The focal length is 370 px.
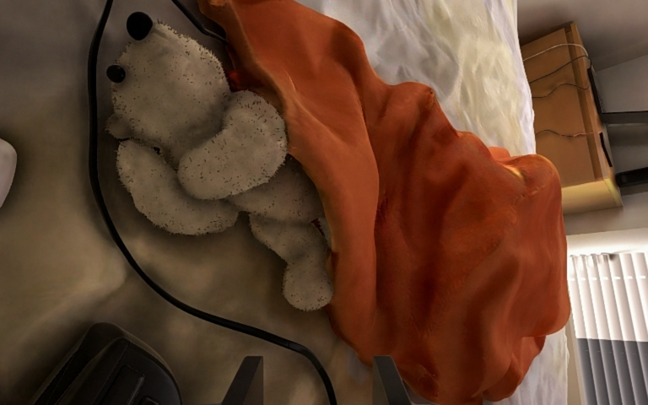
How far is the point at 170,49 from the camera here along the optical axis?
6.88 inches

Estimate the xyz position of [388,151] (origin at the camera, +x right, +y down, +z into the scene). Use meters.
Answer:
(0.058, -0.046, 0.331)

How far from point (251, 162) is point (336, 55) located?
19.1 centimetres

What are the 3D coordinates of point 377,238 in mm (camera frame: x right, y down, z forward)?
(47, 31, 320)

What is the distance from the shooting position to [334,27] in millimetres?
326

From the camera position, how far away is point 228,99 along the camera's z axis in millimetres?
206

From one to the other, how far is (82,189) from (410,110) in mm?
268

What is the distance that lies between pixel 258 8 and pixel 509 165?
27.5 centimetres

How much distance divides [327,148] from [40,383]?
17.6 centimetres

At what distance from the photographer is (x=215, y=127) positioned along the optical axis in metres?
0.193

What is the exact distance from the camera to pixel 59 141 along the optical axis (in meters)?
0.188

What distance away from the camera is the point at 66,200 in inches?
7.12

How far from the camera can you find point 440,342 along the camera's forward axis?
28.4 cm

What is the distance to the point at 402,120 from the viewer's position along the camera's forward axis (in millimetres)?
328

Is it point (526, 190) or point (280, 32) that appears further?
point (526, 190)

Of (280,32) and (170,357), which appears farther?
(280,32)
